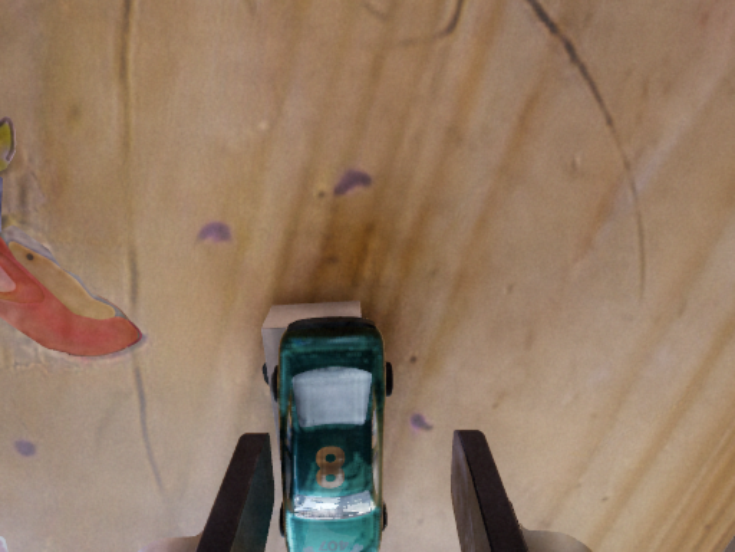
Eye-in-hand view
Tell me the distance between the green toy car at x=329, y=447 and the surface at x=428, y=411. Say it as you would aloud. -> Forty-seven millimetres.
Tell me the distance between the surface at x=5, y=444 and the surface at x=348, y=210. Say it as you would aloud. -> One hundred twenty-eight millimetres.
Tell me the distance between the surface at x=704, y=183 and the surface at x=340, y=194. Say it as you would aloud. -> Ninety-four millimetres.
